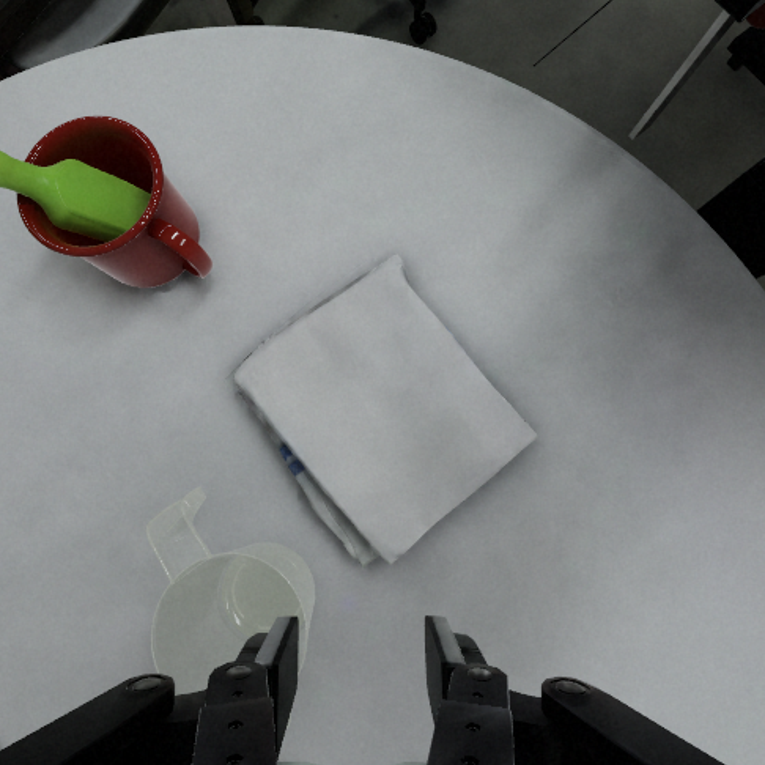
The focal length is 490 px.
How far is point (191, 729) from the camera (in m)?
0.10
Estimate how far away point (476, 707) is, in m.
0.09
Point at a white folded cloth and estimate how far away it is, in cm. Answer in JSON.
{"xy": [414, 432], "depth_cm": 32.7}
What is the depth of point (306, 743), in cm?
32.1
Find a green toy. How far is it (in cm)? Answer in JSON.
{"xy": [76, 183], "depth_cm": 30.0}
